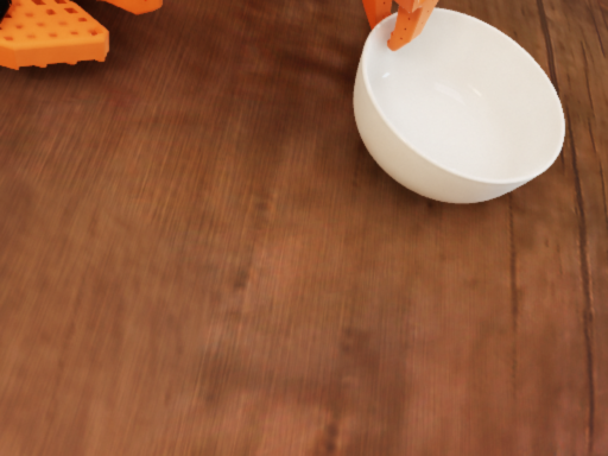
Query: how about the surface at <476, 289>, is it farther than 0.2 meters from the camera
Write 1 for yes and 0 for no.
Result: 1
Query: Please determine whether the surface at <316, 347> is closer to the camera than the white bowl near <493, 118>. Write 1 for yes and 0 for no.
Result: 1
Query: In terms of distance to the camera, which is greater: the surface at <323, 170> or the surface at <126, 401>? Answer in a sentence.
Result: I think the surface at <323, 170>.
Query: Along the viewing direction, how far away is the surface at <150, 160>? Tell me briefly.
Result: Around 0.347 meters.
